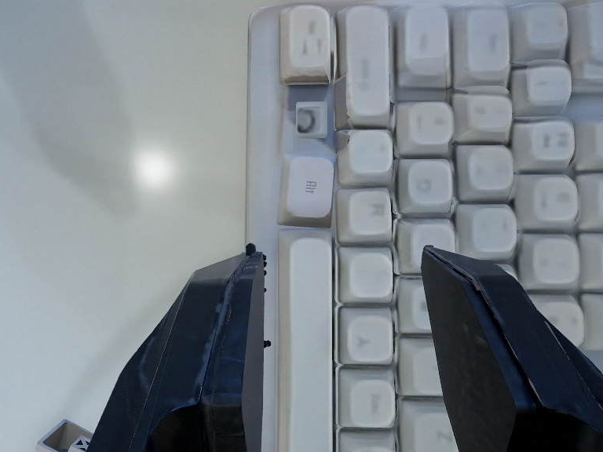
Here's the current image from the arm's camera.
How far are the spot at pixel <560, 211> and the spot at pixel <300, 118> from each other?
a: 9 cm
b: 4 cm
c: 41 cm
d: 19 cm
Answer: a
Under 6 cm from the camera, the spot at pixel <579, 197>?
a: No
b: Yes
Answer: a
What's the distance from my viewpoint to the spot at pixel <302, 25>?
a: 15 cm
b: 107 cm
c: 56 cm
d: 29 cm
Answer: a
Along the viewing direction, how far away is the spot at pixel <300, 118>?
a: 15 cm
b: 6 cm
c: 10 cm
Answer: a
